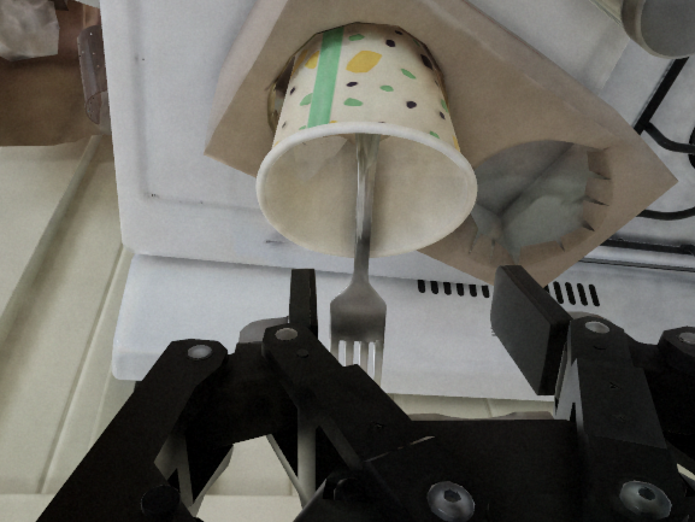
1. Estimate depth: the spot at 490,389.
about 44.0 cm
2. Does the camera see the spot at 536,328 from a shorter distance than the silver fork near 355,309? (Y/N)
Y
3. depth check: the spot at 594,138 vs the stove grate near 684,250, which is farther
the stove grate near 684,250
